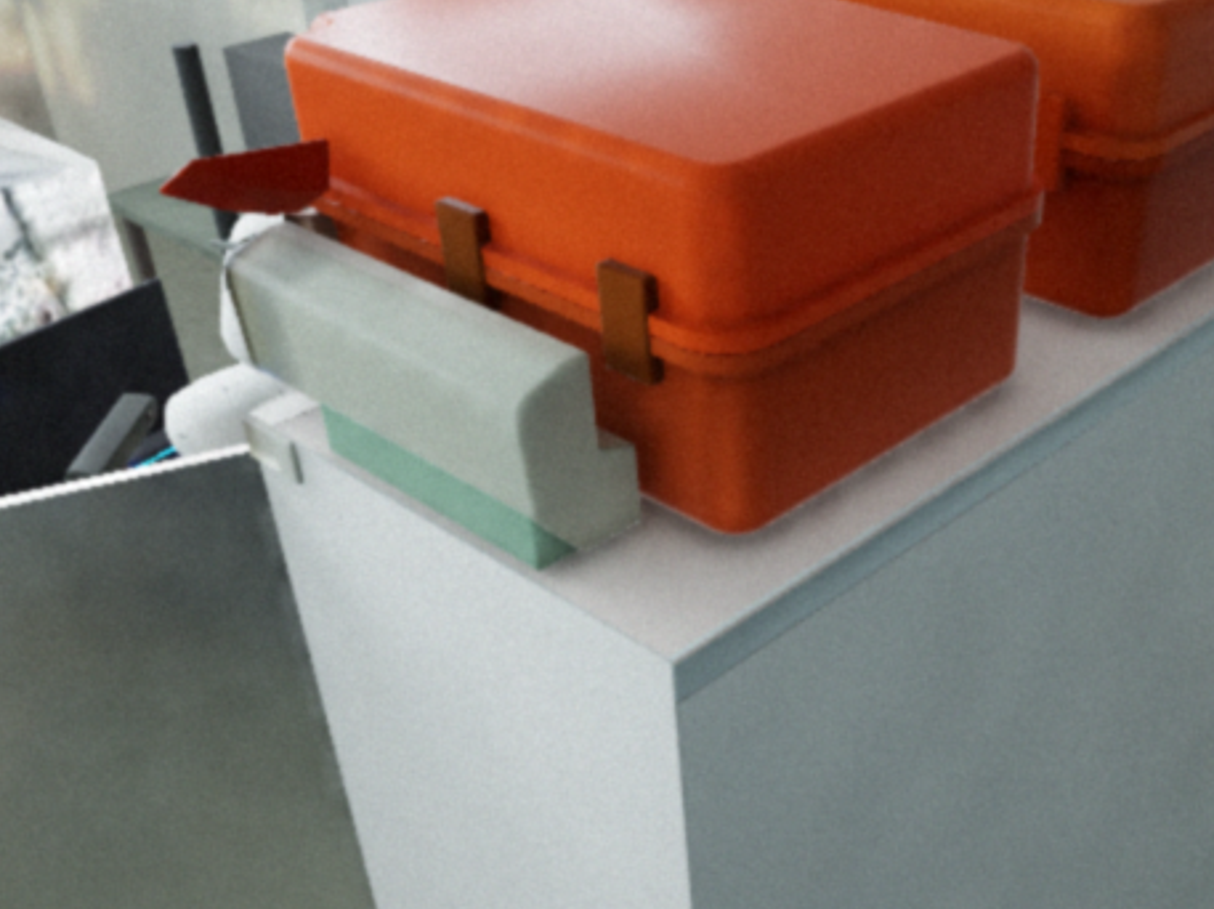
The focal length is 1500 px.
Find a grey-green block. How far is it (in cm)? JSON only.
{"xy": [394, 338], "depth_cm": 94.1}
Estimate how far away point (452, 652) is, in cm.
106.2
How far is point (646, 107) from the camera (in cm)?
91.2
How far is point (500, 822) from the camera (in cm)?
113.9
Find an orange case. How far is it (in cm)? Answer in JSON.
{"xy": [811, 325], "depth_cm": 90.1}
